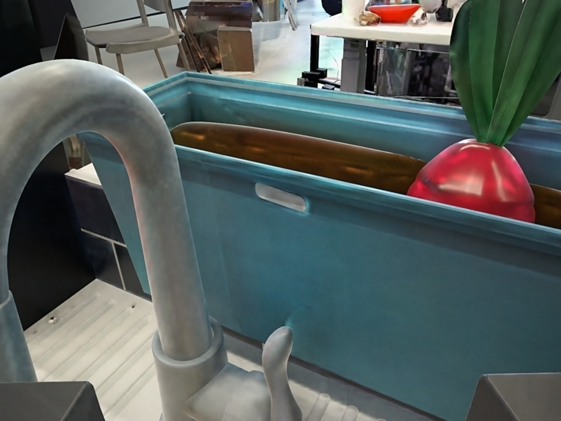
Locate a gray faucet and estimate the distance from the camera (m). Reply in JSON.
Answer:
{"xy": [51, 117], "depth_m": 0.107}

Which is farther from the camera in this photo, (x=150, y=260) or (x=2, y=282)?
(x=150, y=260)

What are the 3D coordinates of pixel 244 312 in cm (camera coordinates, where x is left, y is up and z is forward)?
(1.9, -5.5, 24.3)

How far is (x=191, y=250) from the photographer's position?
7.34 inches

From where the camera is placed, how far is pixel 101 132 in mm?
135

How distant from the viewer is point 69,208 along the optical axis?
13.26 inches

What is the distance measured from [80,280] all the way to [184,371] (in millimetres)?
196

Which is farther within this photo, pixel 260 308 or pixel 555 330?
pixel 260 308

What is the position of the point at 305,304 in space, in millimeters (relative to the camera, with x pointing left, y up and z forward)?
(-12, -45, 214)

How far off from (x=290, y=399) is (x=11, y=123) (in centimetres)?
15.9

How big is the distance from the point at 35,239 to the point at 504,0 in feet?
1.03

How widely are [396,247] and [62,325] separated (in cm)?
27.6

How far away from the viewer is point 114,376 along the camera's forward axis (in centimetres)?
29.6

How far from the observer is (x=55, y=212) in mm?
327

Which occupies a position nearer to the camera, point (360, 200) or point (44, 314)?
point (360, 200)

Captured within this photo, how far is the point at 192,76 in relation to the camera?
293 millimetres

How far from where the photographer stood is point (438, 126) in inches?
8.89

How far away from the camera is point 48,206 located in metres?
0.32
